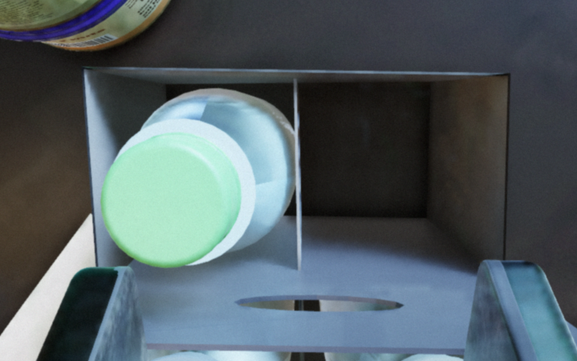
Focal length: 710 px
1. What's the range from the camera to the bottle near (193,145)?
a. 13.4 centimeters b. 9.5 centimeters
a
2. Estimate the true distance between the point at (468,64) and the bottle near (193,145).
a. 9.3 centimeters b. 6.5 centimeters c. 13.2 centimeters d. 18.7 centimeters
d
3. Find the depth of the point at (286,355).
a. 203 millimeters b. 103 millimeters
a
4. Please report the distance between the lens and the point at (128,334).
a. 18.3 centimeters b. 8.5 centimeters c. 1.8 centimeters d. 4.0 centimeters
b
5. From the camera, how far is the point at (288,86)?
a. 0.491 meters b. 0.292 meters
b
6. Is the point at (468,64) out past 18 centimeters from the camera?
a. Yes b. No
a
